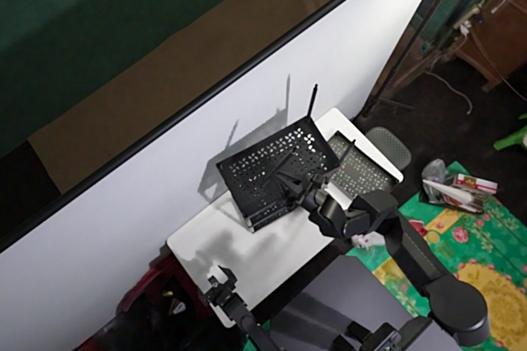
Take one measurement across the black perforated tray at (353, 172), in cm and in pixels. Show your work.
Real size ≈ 19.8 cm
Opposite edges: (349, 198), (377, 162)
Apparent size = √((377 − 349)² + (198 − 162)²) = 46 px
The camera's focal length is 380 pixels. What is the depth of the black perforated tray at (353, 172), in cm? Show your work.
Distance = focal length × real size ÷ apparent size = 380 × 19.8 ÷ 46 = 163.6 cm
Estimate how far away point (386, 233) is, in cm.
117.3
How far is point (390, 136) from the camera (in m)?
1.97
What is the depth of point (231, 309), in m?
1.27
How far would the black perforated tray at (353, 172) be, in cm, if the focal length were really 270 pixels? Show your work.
Distance = focal length × real size ÷ apparent size = 270 × 19.8 ÷ 46 = 116.2 cm
